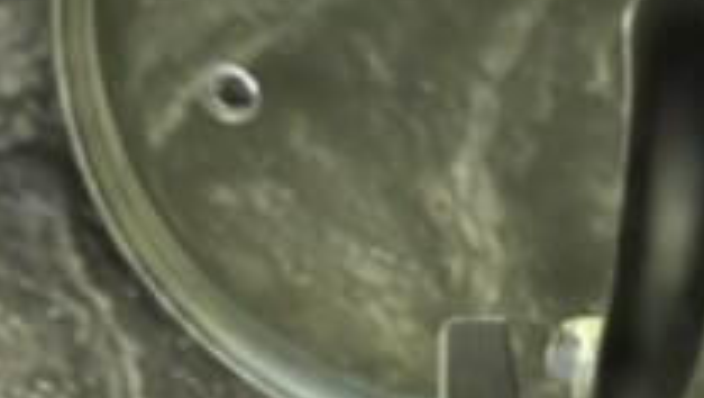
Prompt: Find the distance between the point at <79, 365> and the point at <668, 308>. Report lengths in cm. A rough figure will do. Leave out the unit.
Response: 14

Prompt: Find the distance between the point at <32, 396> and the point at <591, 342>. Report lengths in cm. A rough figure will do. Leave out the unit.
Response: 11

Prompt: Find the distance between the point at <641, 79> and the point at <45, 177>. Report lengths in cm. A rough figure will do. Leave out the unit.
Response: 12

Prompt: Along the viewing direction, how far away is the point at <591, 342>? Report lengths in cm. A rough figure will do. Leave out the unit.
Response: 23

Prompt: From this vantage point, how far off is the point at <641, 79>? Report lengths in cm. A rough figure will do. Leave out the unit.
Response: 18

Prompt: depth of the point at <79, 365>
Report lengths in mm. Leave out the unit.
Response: 282

